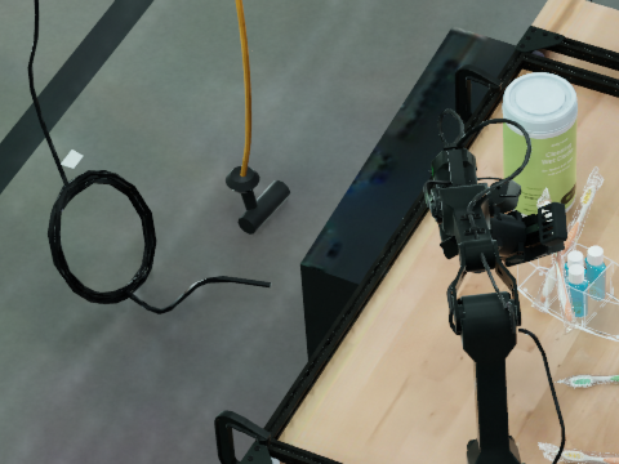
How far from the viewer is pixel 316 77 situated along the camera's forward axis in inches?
240.12

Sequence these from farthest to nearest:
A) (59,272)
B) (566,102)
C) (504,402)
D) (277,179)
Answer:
(277,179)
(59,272)
(566,102)
(504,402)

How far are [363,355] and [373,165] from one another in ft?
2.374

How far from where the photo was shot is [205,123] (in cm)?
602.7

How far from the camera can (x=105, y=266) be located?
5776 mm

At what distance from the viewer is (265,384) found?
18.214ft

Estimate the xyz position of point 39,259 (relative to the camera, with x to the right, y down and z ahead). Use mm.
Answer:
(-498, 51, 5797)

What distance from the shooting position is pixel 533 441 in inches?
170.50

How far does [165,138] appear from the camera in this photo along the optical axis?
236.36 inches

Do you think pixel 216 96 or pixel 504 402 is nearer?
pixel 504 402

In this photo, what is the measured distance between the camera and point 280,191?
583.7cm

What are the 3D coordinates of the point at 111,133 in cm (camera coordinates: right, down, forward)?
(-37.9, -18.9, 602.2)

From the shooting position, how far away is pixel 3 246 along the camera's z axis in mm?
5825

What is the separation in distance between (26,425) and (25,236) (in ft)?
1.530

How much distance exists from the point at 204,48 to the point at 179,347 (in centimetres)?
79.2

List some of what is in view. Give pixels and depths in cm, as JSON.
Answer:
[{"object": "orange toothbrush", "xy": [589, 192], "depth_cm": 444.9}, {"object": "green toothbrush", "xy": [577, 379], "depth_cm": 437.9}, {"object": "clear plastic divided holder", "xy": [617, 304], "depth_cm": 439.4}]

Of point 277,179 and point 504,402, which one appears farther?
point 277,179

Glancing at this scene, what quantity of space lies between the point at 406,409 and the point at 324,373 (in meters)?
0.136
